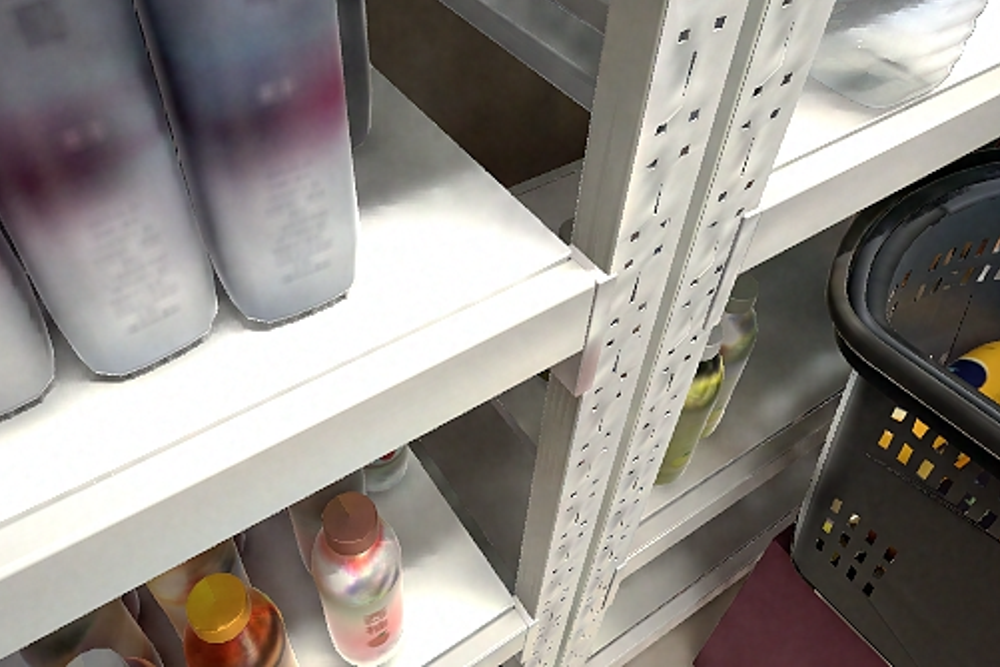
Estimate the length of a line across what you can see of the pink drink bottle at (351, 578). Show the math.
Real size: about 6.2 cm
Edge pixels: (315, 581), (403, 576)
Size in the image = sqrt((403 - 315)^2 + (581 - 576)^2) = 88 px
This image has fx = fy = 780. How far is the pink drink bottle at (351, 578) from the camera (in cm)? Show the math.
Depth = focal length * real size / size in the image = 780 * 6.2 / 88 = 55.0 cm
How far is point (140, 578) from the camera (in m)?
0.31
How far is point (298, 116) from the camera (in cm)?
27.7
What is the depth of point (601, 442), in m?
0.50
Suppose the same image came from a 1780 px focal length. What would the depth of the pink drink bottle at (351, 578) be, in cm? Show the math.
Depth = focal length * real size / size in the image = 1780 * 6.2 / 88 = 125.4 cm
